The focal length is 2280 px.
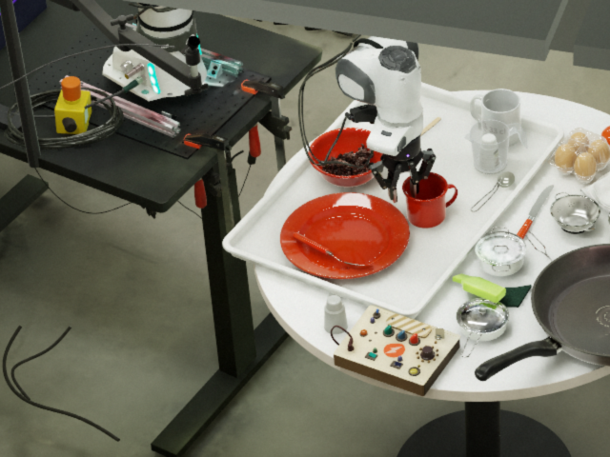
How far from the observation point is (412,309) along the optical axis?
435.1 cm

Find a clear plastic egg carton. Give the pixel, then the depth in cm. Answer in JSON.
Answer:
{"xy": [574, 155], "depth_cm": 460.9}

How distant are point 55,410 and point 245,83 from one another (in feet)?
2.83

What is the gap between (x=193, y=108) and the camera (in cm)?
478.3

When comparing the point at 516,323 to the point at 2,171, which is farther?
the point at 2,171

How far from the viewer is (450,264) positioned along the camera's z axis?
14.701 feet

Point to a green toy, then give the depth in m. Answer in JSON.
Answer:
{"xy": [468, 283], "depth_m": 4.393}

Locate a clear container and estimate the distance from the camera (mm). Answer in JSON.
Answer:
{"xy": [491, 154], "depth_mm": 4637}

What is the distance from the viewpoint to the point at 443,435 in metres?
5.11

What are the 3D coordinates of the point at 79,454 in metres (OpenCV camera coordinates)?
(-0.511, 0.513, 5.167)

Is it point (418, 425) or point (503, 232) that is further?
point (418, 425)

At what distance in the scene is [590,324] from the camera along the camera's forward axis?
432.8 cm

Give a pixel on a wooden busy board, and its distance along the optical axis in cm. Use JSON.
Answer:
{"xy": [419, 361], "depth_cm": 425.0}

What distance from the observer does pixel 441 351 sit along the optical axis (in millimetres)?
4265

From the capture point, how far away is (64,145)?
185.38 inches

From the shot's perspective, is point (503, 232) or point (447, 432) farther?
point (447, 432)

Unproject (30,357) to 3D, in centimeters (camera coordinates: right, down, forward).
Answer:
(-61.9, 29.2, 515.2)

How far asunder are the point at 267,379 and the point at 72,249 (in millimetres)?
696

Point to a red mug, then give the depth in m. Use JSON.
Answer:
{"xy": [432, 189], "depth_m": 4.592}

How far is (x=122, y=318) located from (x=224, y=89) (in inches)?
35.00

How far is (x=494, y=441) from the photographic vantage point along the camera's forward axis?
4.92 m

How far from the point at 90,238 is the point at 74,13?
81.6 cm
